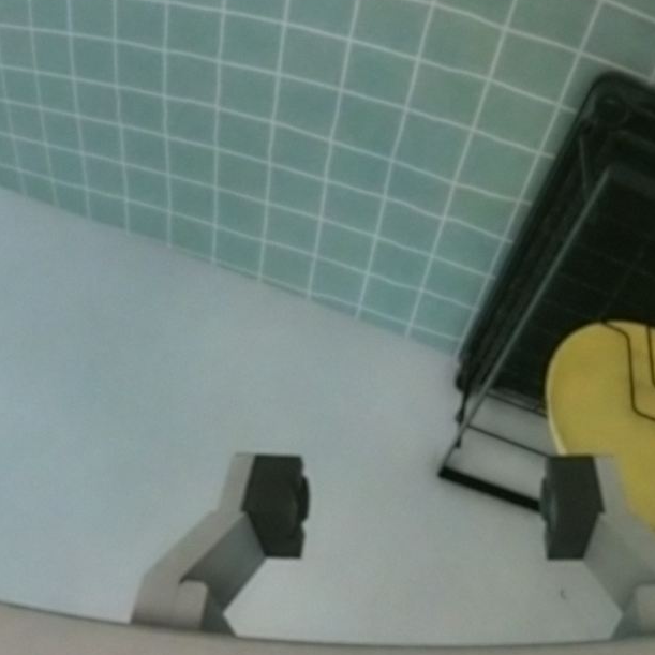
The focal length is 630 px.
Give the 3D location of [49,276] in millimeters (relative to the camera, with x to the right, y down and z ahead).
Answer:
(-273, -53, 573)

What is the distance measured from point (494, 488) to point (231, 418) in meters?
0.22

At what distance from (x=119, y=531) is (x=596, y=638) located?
0.37 metres

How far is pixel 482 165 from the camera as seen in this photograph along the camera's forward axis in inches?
16.82

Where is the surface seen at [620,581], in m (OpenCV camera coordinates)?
(0.056, 0.049, 0.105)

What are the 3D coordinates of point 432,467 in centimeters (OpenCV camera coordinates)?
(8.5, 11.4, 49.6)

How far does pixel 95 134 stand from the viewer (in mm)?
541

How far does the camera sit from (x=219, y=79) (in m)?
0.46

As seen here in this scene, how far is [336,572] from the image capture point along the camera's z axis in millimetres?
428

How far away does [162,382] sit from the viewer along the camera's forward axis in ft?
1.69

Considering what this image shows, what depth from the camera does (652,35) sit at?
31.5 centimetres

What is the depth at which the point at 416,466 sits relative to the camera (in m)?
0.49

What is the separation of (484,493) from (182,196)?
36.9cm

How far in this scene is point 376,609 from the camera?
1.354 ft

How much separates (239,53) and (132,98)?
11.9 centimetres

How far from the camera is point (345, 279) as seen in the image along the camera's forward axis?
0.56 metres
